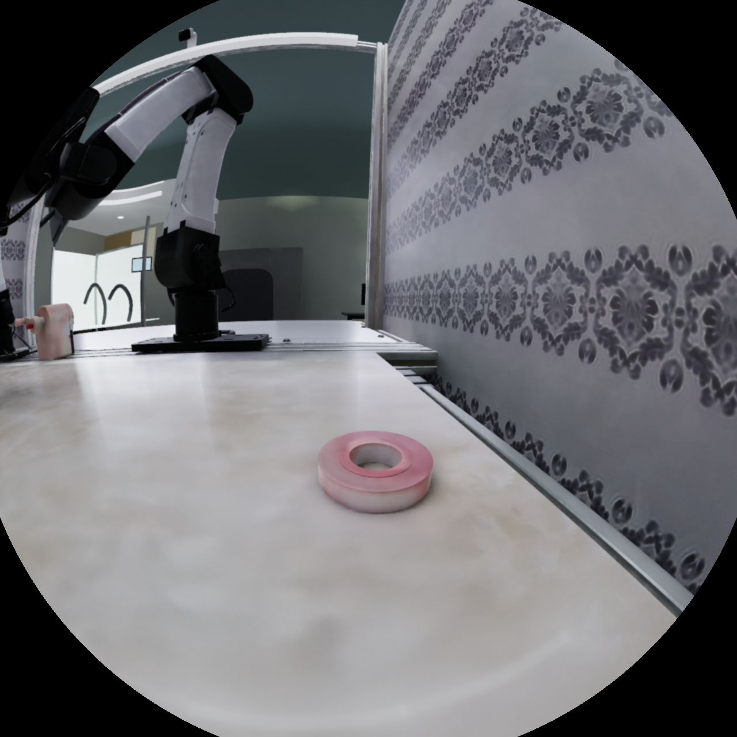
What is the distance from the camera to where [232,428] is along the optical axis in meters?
0.114

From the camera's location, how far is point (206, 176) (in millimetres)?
250

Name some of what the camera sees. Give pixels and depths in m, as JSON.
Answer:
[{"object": "pink crank pencil sharpener", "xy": [61, 333], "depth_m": 0.236}, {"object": "small pink tape roll", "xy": [341, 482], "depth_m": 0.070}]

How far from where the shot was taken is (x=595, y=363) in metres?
0.123

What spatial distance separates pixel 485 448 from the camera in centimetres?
10.4

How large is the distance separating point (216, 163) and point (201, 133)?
52mm

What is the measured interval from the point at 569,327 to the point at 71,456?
27.6 centimetres

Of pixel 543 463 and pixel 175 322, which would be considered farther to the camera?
pixel 175 322

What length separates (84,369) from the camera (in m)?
0.188

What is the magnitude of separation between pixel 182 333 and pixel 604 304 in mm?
411

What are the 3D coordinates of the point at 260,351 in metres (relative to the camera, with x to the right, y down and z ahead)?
(-0.129, -0.020, 0.310)

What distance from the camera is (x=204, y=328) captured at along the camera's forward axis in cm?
30.2

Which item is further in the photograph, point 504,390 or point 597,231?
point 504,390

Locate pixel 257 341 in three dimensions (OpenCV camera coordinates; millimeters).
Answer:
(-133, -32, 310)

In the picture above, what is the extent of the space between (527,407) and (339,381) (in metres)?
0.145

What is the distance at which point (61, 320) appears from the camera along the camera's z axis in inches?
9.18

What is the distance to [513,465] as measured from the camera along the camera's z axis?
0.121m

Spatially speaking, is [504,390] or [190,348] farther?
[190,348]
